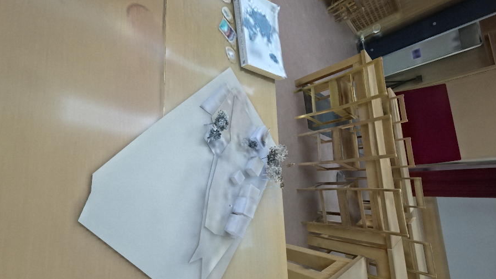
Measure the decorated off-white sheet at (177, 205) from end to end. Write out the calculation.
Real size ~ 49.4 cm
Edge pixels: (132, 263), (254, 109)
Apparent size = sqrt((254 - 132)**2 + (263 - 109)**2) = 196 px
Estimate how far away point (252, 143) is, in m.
0.54
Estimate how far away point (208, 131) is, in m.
0.50
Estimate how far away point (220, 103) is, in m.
0.54
